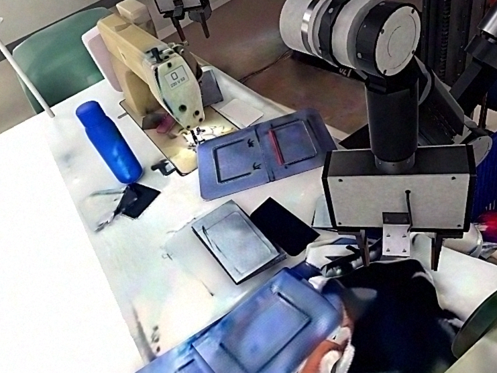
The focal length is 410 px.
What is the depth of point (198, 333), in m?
0.619
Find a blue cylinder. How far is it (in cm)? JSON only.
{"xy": [106, 131], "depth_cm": 83.6}
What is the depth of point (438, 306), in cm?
50.5
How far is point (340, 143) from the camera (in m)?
1.478
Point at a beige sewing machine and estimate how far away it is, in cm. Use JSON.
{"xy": [176, 84], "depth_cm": 82.4}
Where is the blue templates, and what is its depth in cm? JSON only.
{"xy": [294, 306], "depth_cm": 59.7}
